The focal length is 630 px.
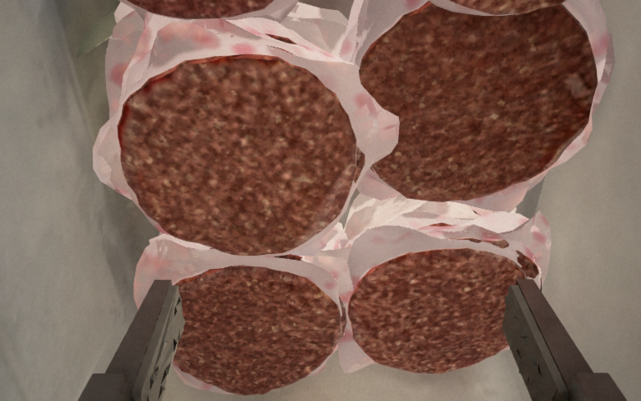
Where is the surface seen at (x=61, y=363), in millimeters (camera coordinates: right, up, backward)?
(-136, -86, -333)

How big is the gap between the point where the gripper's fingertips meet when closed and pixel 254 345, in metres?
0.244

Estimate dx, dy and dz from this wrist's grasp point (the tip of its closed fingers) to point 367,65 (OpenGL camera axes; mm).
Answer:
(16, 92, -134)

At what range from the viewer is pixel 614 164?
1.035 ft

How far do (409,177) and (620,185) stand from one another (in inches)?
4.11

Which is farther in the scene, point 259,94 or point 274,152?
point 274,152

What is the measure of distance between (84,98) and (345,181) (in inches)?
5.99

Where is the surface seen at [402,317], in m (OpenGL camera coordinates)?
(0.052, -0.074, -0.398)

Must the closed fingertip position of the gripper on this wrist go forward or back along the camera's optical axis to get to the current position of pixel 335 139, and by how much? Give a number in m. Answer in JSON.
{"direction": "forward", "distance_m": 0.142}

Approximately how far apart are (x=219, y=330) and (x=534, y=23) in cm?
24.7

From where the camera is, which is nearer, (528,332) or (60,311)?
(528,332)

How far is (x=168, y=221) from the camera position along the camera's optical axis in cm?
33.6

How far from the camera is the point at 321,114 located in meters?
0.301

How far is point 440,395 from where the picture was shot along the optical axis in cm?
44.3

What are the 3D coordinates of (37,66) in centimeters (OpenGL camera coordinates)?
(-13.2, 6.2, -29.5)

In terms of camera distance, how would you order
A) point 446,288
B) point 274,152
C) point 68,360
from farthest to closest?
1. point 446,288
2. point 68,360
3. point 274,152

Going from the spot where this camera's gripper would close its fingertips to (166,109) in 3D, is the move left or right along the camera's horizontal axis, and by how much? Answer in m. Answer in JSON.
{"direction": "left", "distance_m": 0.078}

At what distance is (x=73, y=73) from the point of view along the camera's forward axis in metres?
0.334

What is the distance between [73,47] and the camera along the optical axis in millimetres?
331

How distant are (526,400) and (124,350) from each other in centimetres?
36.4

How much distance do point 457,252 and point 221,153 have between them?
147 mm

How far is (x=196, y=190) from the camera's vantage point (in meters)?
0.324

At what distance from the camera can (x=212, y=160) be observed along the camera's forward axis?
1.029ft

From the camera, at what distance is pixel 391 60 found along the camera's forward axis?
299 millimetres

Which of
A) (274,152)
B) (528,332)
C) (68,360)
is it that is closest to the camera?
(528,332)

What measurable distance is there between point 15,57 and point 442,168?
0.698ft

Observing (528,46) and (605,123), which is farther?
(605,123)
